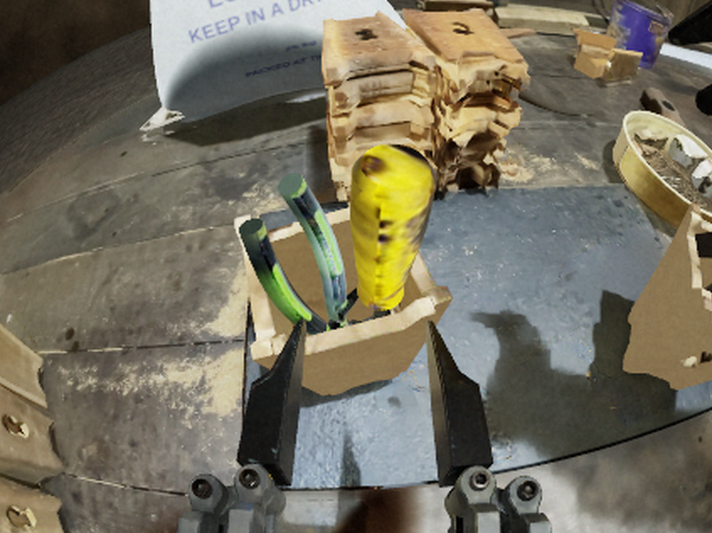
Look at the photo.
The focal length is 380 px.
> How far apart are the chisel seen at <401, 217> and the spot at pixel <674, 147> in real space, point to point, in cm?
Roughly 66.1 cm in a straight line.
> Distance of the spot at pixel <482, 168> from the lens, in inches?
17.4 in from the camera.
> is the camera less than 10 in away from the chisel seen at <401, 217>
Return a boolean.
True
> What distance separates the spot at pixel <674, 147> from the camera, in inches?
I'd estimate 18.6 in.
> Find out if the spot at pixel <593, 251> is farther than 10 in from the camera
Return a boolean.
True
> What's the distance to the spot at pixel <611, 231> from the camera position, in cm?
Estimated at 41.1 cm.
